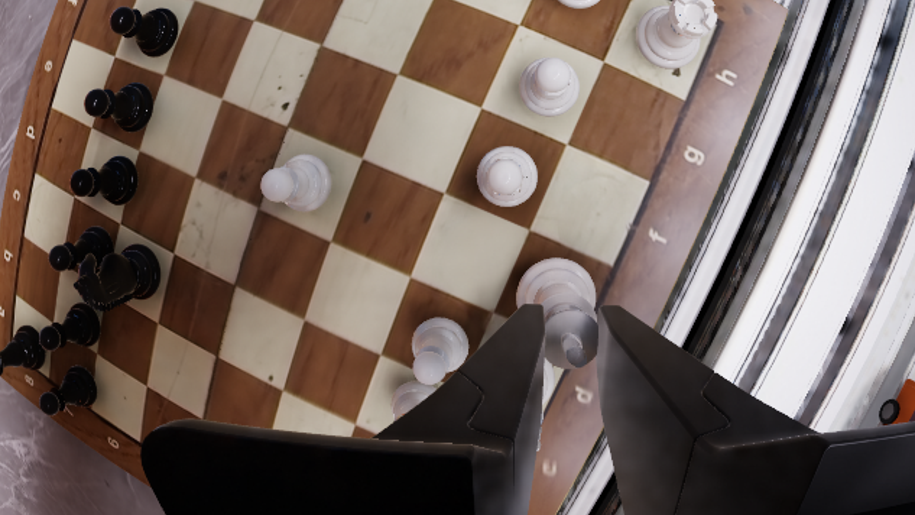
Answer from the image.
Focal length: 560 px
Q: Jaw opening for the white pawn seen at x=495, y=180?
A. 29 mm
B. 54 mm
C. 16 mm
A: C.
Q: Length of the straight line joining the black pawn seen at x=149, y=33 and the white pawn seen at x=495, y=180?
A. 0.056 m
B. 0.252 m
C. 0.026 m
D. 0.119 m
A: D.
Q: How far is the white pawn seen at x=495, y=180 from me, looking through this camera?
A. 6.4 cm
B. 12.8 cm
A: B.
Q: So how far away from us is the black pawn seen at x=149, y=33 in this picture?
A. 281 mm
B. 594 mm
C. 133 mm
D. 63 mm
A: C.
